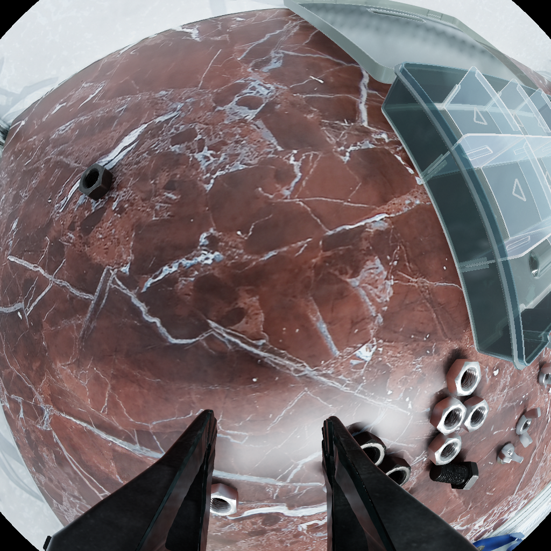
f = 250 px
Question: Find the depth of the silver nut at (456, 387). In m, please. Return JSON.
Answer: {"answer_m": 0.119}

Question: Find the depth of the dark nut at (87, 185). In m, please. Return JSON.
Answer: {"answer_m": 0.138}

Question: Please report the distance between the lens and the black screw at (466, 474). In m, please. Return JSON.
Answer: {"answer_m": 0.105}

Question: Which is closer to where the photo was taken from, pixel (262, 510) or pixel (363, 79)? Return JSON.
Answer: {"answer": "pixel (262, 510)"}

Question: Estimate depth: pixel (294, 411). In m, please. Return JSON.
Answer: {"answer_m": 0.131}

